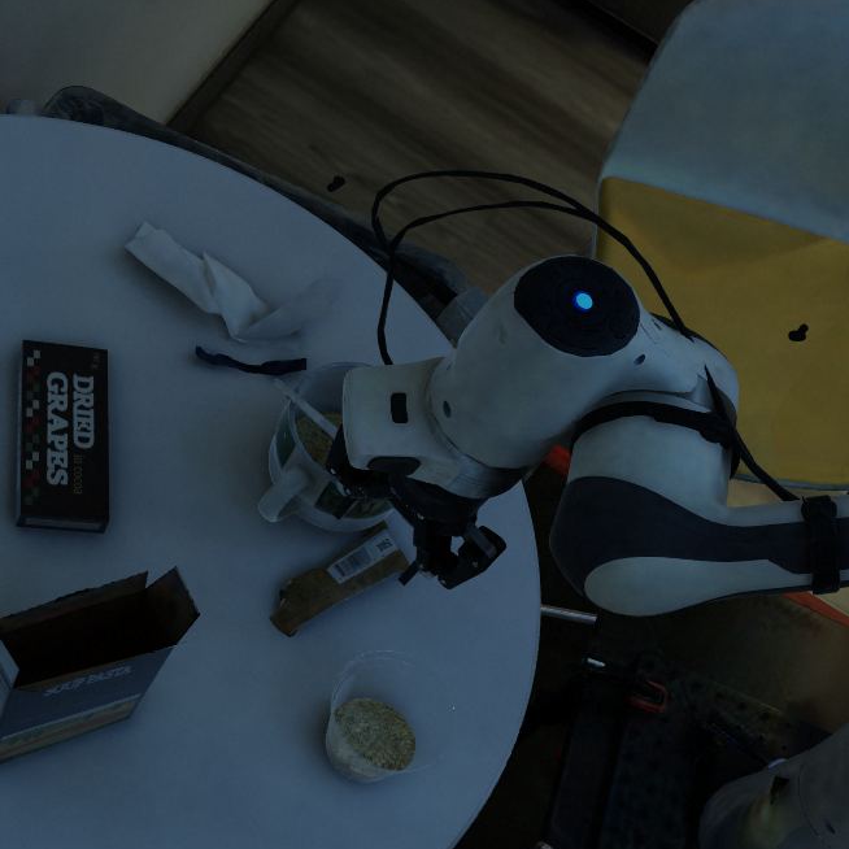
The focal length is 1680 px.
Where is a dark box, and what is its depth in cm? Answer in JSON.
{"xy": [46, 458], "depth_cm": 125.6}
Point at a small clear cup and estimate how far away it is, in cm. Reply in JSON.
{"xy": [430, 700], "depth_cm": 124.5}
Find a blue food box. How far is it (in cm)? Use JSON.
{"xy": [49, 666], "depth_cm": 115.7}
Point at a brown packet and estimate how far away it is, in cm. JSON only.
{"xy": [364, 569], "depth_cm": 132.5}
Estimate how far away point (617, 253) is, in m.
2.057
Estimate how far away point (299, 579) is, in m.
1.297
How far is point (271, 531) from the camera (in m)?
1.327
